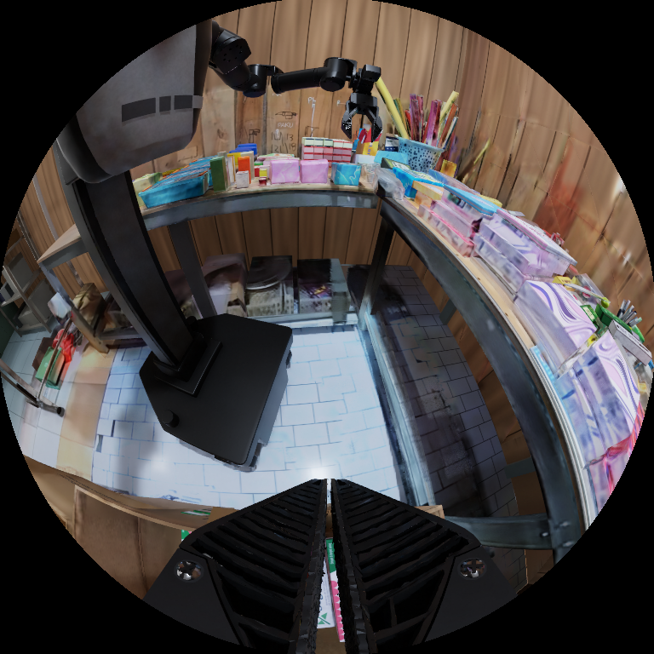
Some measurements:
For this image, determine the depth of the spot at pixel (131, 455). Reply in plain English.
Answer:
Seen from the camera, the spot at pixel (131, 455) lies at a depth of 70.0 cm.
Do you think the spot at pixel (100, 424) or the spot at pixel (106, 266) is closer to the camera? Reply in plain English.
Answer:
Between the spot at pixel (100, 424) and the spot at pixel (106, 266), the one more in the foreground is the spot at pixel (106, 266).
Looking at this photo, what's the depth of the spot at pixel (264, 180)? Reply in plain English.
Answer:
The distance between the lens and the spot at pixel (264, 180) is 62.8 cm.
